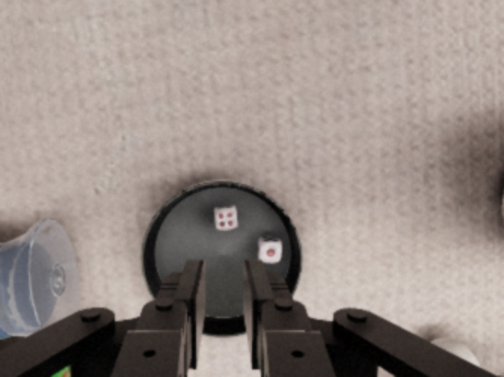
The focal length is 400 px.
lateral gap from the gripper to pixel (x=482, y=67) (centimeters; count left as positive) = -13.3
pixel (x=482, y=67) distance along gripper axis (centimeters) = 7.3
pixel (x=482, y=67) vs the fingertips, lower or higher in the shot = higher
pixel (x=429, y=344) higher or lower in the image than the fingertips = lower
